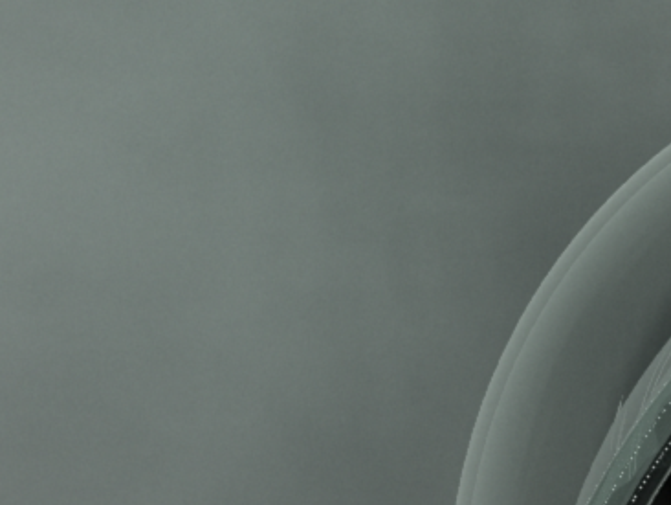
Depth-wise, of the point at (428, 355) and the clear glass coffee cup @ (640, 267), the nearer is the clear glass coffee cup @ (640, 267).
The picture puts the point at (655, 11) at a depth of 6.5 inches.
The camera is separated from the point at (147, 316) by 6.9 inches.
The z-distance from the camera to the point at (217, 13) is 6.7 inches.
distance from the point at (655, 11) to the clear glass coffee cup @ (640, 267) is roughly 2.4 inches
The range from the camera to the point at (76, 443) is 7.0 inches.
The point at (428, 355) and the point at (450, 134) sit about 0.9 inches from each other.
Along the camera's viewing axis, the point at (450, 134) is 6.7 inches out.
